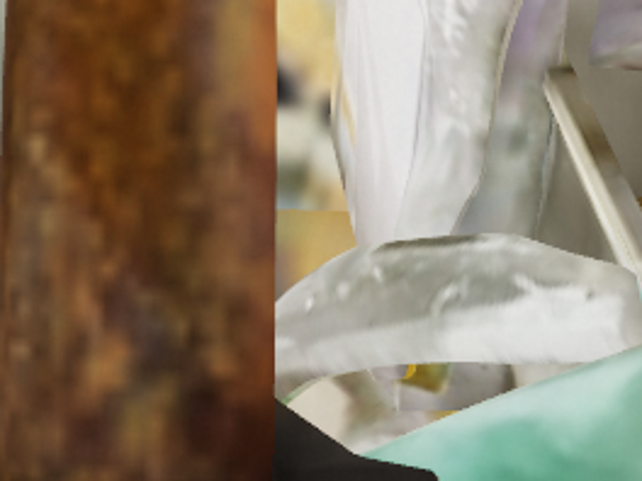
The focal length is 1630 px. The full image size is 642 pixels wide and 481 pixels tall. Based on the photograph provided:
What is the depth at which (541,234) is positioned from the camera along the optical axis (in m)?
1.004

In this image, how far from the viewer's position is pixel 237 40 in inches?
4.56

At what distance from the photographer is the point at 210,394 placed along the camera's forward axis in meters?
0.115

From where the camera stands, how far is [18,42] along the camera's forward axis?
116 mm

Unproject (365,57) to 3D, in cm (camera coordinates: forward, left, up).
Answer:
(118.9, -3.3, 13.3)

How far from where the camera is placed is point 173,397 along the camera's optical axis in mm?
115

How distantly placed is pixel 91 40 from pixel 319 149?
143.1 centimetres

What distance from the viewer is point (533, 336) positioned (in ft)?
2.466

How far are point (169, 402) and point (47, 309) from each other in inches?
0.42

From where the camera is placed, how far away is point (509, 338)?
75.8 centimetres

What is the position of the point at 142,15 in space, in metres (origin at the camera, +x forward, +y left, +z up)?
(0.116, 0.013, 0.016)

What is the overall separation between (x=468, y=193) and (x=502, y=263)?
0.197 m

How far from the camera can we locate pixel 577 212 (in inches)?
36.60

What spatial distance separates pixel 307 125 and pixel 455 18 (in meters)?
0.636

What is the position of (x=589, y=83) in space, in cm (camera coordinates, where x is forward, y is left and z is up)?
(153.6, -24.7, 14.6)

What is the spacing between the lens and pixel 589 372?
58.6 cm
